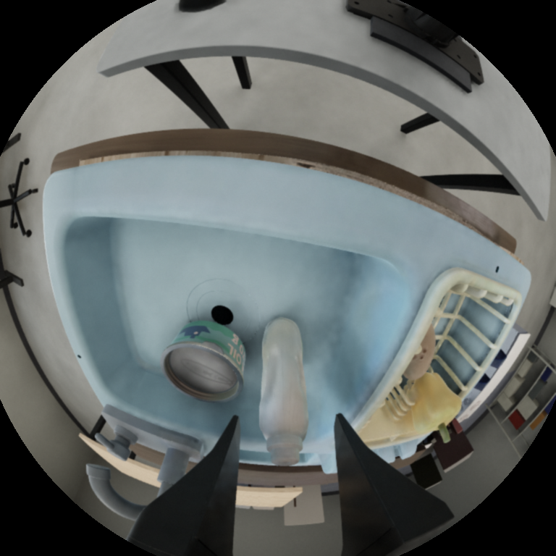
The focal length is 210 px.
The camera depth at the yellow bell pepper at column 436, row 398 is 12.1 centimetres.
From the viewpoint of this photo, the yellow dish rack at column 385, row 418 is 15.4 centimetres away.
Point column 401, row 337 appears at a camera distance of 9.8 centimetres.
Between the yellow dish rack at column 385, row 418 and the yellow bell pepper at column 436, row 398, the distance is 5.7 centimetres.
The white detergent bottle at column 283, row 355 sits 11.1 centimetres from the camera.
The white detergent bottle at column 283, row 355 and point column 401, row 337 are 6.7 centimetres apart.
The camera sees point column 357, row 206 at a depth of 7.4 centimetres.
